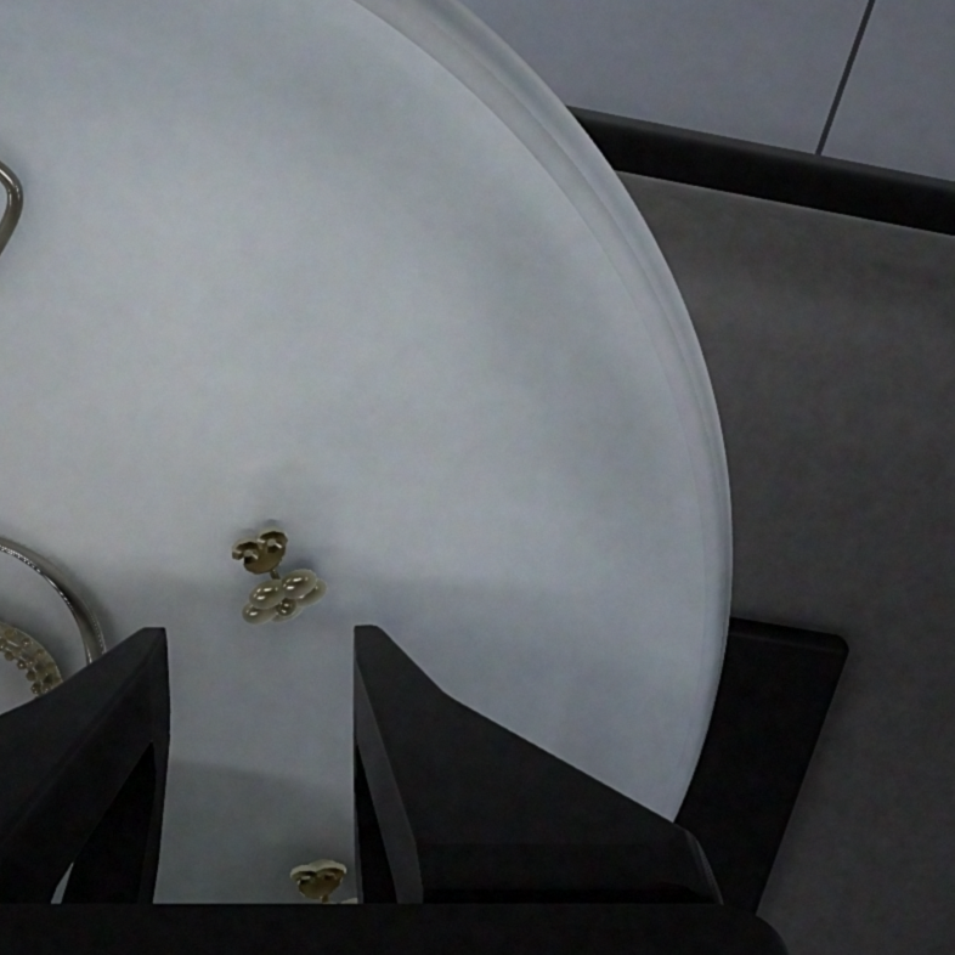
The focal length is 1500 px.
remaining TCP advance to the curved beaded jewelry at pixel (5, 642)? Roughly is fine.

3 cm

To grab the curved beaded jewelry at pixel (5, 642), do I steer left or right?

left

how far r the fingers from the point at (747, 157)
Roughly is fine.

45 cm

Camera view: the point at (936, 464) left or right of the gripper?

right

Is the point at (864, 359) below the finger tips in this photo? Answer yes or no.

no

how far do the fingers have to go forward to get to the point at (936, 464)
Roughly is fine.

31 cm

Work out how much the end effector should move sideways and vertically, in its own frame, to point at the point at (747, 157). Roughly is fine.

right: 17 cm, down: 5 cm

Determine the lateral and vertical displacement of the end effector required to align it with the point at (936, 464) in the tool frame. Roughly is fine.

right: 21 cm, down: 13 cm

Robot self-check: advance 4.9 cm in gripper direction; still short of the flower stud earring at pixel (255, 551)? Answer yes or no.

no

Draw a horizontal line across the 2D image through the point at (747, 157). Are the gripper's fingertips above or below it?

below

